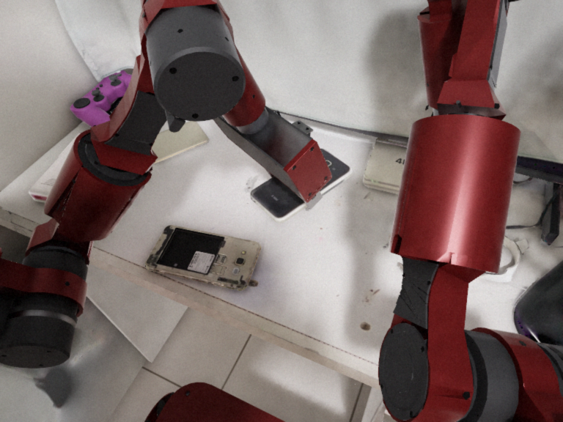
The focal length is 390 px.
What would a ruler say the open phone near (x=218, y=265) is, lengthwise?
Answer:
Estimated 152 millimetres.
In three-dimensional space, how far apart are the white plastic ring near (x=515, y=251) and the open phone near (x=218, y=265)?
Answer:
Close to 398 millimetres.
